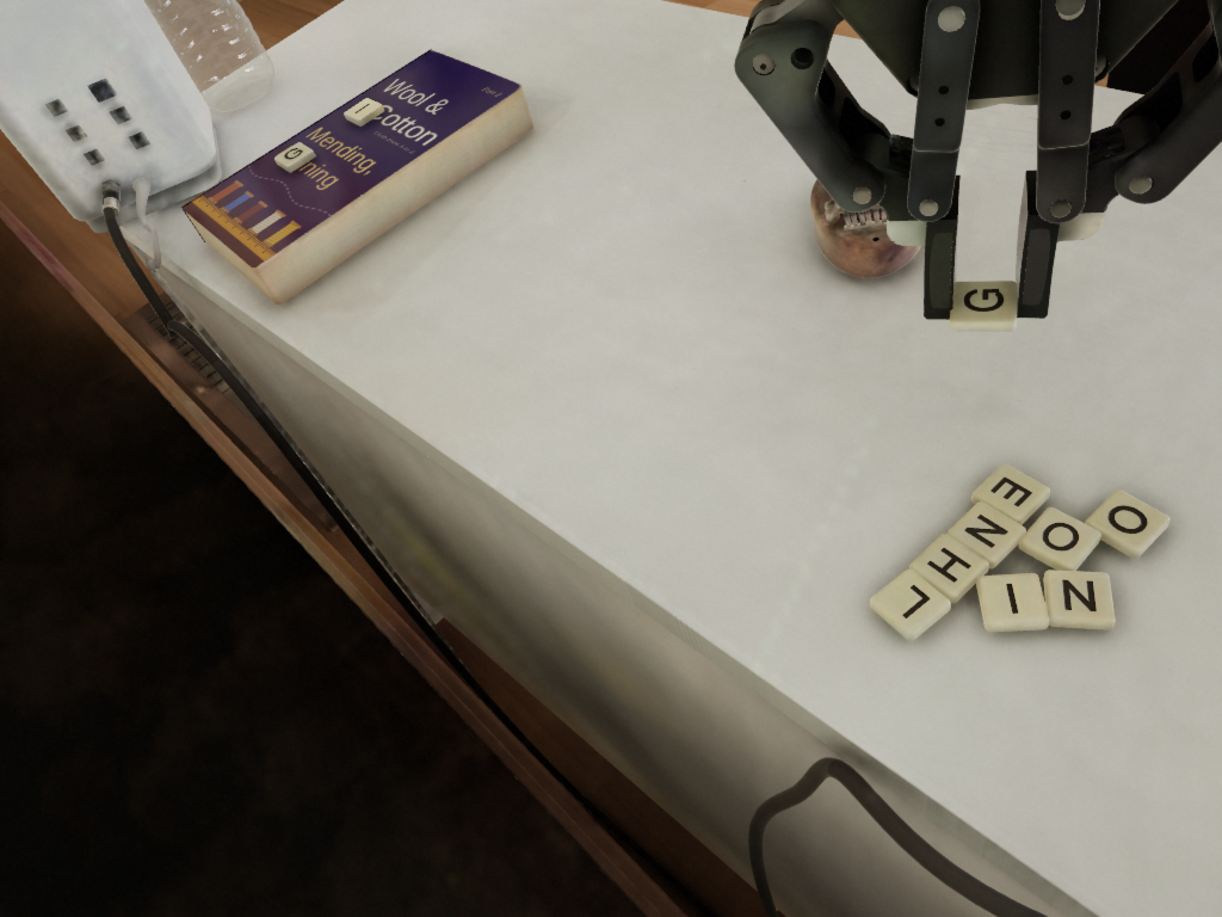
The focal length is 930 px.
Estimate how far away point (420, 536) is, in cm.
69.3
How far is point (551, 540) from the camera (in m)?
0.384
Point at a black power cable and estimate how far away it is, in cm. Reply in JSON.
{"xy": [980, 891], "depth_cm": 25.5}
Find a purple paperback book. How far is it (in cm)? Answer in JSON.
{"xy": [313, 229], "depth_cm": 50.6}
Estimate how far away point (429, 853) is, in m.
0.945
